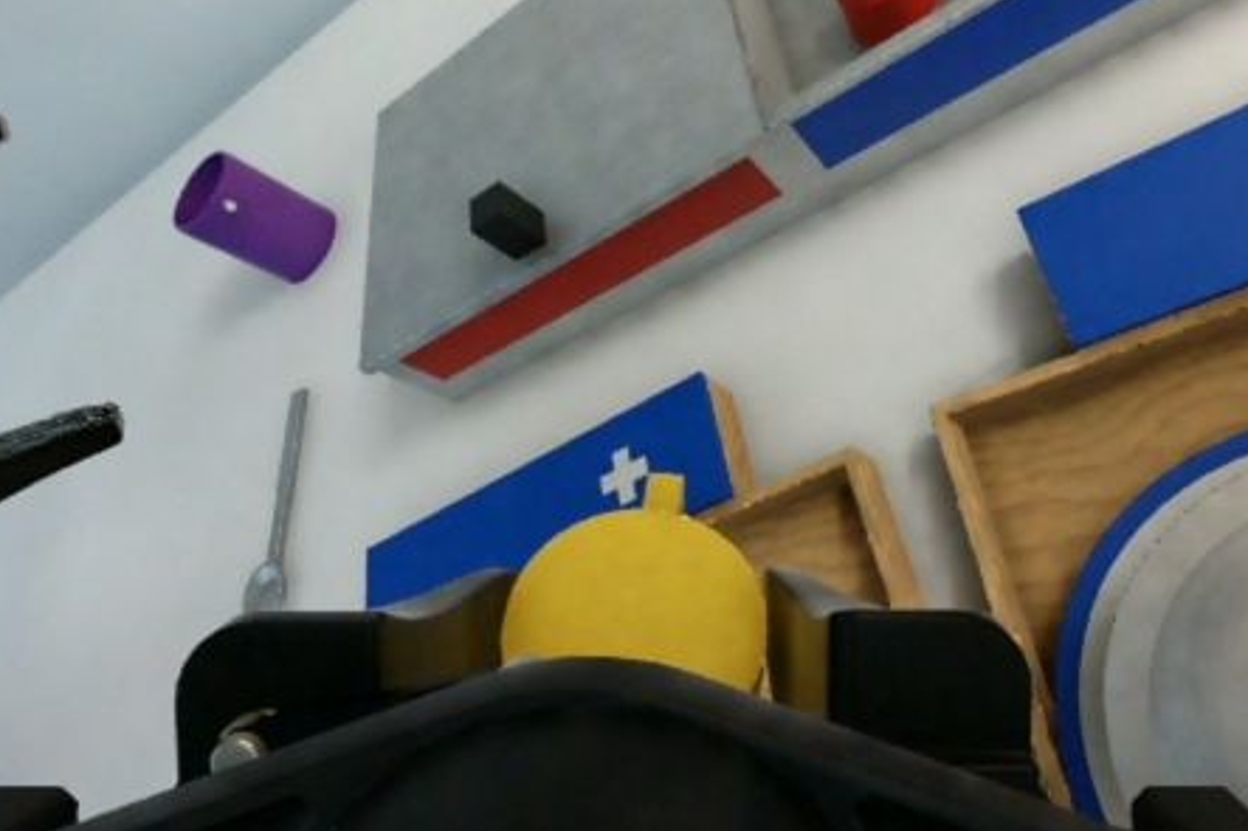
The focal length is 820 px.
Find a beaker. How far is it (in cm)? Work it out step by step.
Position in the image: (221, 198)
Edge pixels: (236, 259), (276, 180)
Size in the image = √((276 − 236)² + (259 − 180)²) = 89 px
Physical size ≈ 4.8 cm
Depth = focal length × physical size / size in the image = 820 × 4.8 / 89 = 44.2 cm
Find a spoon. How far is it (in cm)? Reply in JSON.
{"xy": [266, 590], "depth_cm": 37.8}
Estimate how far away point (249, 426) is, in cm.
45.0
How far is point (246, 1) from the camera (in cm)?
58.6
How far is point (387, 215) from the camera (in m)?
0.35
